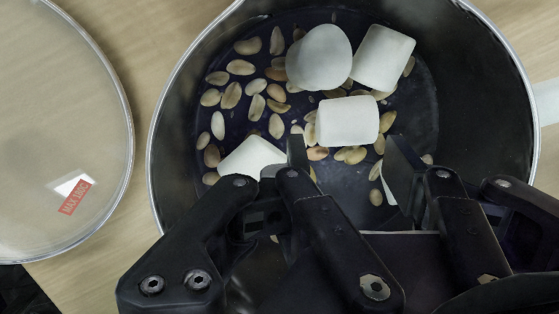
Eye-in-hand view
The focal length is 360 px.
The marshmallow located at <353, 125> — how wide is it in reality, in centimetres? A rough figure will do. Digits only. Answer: 4
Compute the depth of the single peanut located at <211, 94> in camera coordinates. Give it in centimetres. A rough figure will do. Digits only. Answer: 20
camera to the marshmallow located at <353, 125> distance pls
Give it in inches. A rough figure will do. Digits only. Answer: 7
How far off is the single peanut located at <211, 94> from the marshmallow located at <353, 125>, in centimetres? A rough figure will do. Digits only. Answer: 8
